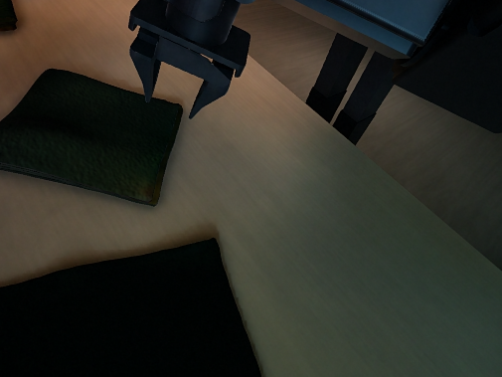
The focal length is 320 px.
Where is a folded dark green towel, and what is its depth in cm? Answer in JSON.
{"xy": [91, 117], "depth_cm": 35.4}
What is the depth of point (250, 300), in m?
0.279
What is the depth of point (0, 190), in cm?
29.5
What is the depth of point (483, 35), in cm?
13.5
